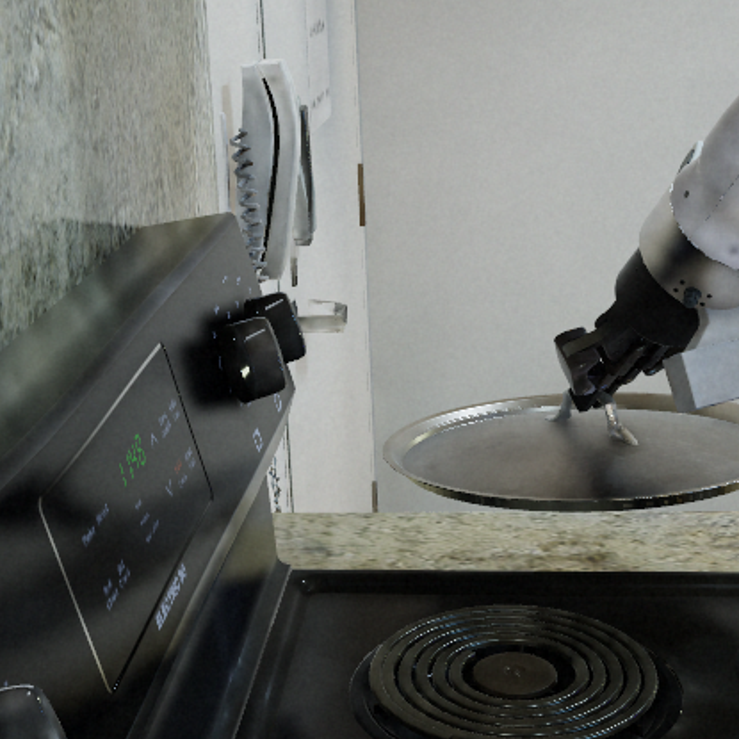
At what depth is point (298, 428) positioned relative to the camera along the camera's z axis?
1.941 meters

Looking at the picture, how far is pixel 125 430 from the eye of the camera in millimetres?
725

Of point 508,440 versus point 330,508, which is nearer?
point 508,440

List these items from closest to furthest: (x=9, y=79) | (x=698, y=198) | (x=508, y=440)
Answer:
(x=9, y=79) < (x=698, y=198) < (x=508, y=440)

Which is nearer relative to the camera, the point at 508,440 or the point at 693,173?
the point at 693,173

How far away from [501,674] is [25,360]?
0.397 m

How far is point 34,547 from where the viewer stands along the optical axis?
0.585m

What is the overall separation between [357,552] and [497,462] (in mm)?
294

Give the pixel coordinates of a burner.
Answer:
(453, 720)

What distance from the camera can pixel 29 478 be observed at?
0.595 meters

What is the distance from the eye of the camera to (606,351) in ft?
3.429

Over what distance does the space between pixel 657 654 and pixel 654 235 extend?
0.287m

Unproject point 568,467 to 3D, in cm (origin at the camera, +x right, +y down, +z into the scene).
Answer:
(14.3, 7.0, 105.4)

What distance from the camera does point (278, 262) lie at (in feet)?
5.026

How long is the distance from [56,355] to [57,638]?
195 millimetres

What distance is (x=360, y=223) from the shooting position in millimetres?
2724

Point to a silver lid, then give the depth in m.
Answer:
(446, 449), 1.140 m

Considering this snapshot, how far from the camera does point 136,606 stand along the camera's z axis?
683mm

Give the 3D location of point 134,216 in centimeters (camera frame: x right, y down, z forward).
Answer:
(-16.7, -10.9, 105.3)
